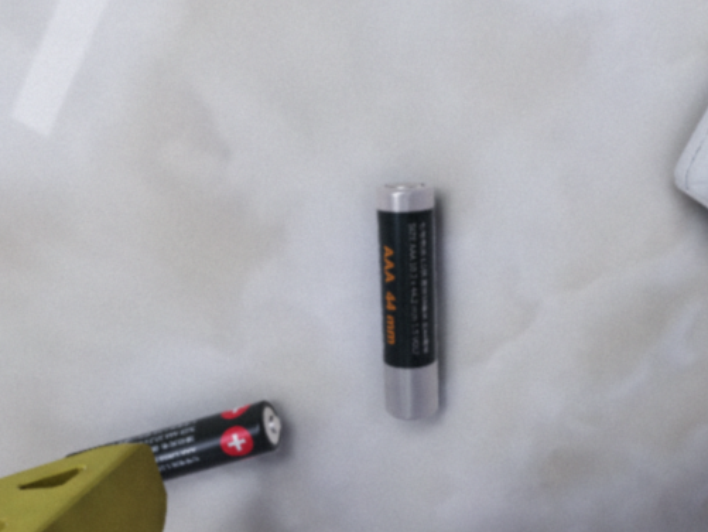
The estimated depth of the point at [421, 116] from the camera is 117 mm.
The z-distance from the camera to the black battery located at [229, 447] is 126 mm.
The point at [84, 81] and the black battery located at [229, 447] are 71 mm apart.
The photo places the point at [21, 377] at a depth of 139 mm.
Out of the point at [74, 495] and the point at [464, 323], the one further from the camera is the point at [464, 323].
